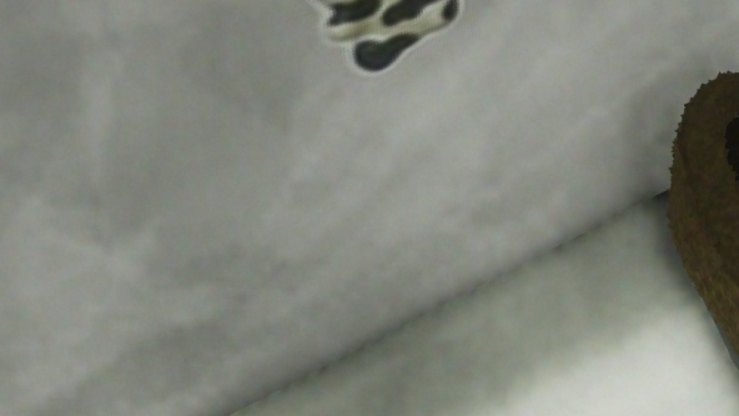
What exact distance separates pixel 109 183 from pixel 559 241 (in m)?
0.17

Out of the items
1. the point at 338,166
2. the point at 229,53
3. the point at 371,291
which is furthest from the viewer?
the point at 371,291

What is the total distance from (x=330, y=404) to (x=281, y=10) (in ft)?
0.51

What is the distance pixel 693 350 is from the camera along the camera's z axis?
31.2cm

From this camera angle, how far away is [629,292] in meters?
0.33

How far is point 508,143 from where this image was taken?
0.31 metres

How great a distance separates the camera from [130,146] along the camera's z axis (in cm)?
25.9

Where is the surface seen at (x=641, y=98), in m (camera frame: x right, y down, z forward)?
(0.091, -0.037, 0.313)

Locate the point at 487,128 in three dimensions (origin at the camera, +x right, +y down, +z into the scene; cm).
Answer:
(3.7, -2.5, 29.8)

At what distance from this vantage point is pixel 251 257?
0.30 m

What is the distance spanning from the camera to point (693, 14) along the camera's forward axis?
29.4 centimetres

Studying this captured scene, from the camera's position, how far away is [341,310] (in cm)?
33.6

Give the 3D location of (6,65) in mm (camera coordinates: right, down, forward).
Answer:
(-84, -33, 232)

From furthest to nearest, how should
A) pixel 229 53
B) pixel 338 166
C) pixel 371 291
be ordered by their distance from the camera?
pixel 371 291 > pixel 338 166 > pixel 229 53

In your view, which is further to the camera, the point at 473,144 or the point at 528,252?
the point at 528,252

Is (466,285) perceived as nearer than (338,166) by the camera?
No

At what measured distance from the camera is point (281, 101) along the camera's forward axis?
0.870 feet

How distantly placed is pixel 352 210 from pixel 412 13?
7.2cm

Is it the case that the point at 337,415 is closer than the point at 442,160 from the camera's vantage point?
No

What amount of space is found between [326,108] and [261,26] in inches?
1.36

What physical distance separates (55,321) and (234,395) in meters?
0.08

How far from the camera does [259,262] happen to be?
0.31 meters

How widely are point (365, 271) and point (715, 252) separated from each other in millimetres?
118
